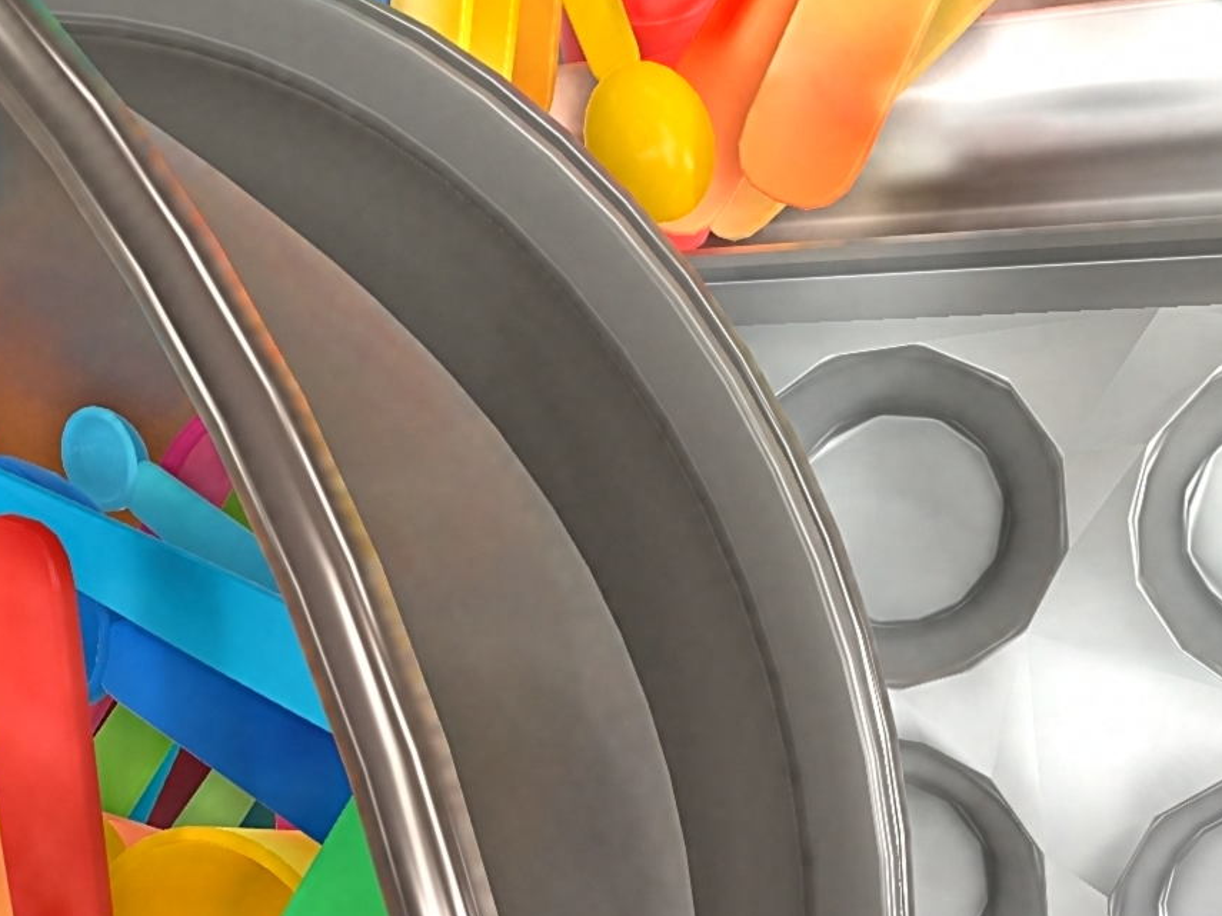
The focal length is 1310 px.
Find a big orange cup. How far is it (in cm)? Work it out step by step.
Position in the image: (853, 75)
Edge pixels: (790, 20), (906, 73)
Span in pixels = sqrt((906 - 790)**2 + (73 - 20)**2) = 128 px
Actual span ~ 2.1 cm
Distance = focal length * actual span / span in pixels = 1310 * 2.1 / 128 = 21.5 cm
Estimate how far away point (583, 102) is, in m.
0.25
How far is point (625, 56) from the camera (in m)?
0.23
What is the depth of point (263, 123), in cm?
19.5
